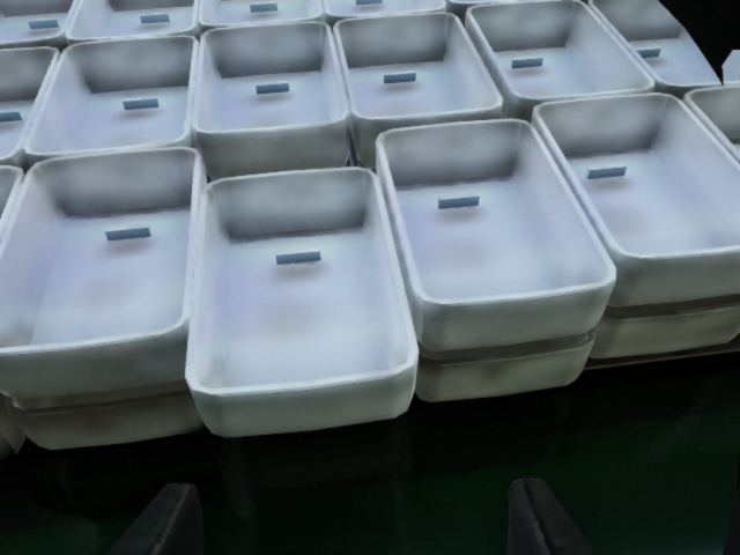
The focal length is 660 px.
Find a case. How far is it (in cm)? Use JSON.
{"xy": [278, 326], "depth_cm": 13.6}
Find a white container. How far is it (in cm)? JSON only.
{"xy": [494, 229], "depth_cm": 15.7}
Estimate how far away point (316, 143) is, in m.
0.165
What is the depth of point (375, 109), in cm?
19.6
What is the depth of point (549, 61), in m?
0.215
